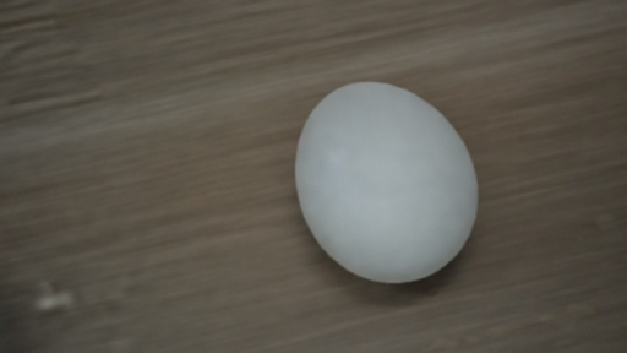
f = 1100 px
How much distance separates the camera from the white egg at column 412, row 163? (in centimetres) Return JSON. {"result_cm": 25.6}
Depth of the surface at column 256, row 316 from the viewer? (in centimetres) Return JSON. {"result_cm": 28.7}
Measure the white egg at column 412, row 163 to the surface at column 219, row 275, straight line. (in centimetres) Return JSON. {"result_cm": 6.7}
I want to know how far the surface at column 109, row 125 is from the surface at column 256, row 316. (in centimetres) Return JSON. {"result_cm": 7.4}
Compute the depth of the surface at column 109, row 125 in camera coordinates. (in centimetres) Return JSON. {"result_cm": 31.6}
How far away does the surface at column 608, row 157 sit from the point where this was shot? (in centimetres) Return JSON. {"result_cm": 30.5}
